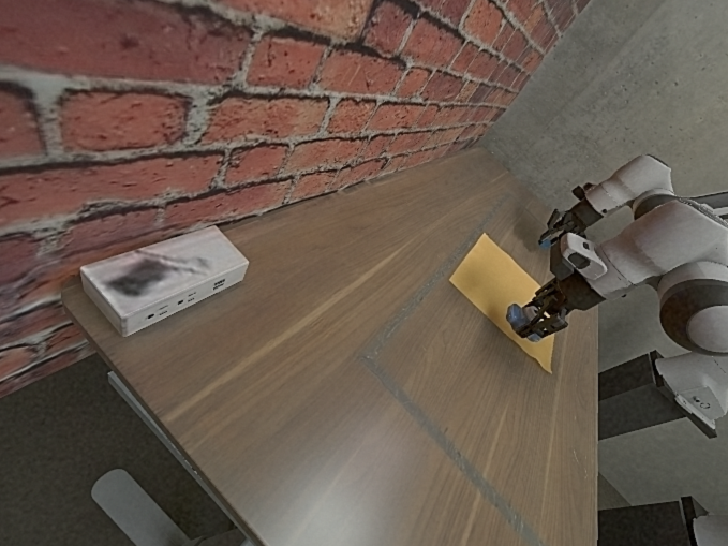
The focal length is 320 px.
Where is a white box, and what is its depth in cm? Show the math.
Location: (152, 284)
Edge pixels: (151, 244), (182, 309)
Size in the image = √((182 − 151)² + (309 − 244)²) = 72 px
Actual size ≈ 8.2 cm
Distance from the camera = focal length × actual size ÷ size in the image = 320 × 8.2 ÷ 72 = 36.4 cm
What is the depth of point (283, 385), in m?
0.390
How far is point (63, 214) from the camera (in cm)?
28.9
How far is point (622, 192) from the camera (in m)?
0.828
